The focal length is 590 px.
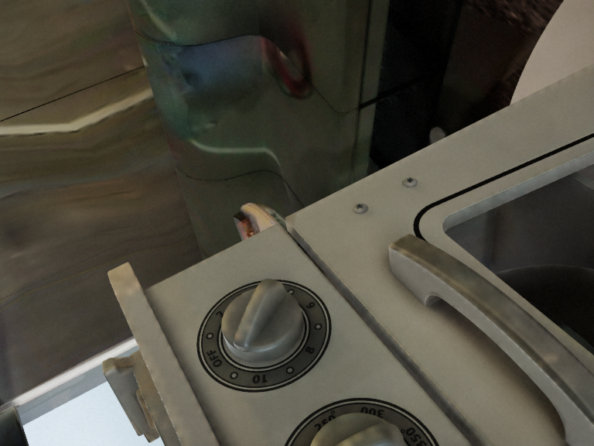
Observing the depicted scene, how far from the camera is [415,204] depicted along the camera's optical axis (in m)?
0.30

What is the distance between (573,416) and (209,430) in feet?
0.41

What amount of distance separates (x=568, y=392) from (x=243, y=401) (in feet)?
0.39

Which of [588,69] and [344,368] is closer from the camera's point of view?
[344,368]

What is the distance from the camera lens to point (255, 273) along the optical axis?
281 millimetres

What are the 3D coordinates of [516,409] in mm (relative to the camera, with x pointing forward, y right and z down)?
(210, 79, 67)

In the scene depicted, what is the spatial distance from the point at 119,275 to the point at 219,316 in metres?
0.06

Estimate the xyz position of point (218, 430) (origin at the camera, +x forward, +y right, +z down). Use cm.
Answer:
(22.4, -3.0, 7.9)

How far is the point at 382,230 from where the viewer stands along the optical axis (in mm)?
287

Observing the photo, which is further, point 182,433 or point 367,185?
point 367,185

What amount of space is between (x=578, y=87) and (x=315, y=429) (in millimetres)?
261

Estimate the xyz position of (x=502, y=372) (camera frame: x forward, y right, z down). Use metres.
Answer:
(0.221, 0.078, 0.056)

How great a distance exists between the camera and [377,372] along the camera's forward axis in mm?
231

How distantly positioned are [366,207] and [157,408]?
148mm

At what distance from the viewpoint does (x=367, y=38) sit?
165.2 cm

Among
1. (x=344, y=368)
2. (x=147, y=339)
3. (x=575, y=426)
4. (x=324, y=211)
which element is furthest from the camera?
(x=324, y=211)

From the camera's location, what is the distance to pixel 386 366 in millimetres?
233

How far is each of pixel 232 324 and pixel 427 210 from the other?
0.11m

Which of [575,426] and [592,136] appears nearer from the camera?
[575,426]

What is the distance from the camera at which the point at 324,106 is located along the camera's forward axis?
1915 millimetres

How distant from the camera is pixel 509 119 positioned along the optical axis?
33.7 centimetres

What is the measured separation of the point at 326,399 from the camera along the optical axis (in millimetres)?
226

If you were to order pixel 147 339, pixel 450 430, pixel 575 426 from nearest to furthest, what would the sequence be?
pixel 575 426 → pixel 450 430 → pixel 147 339
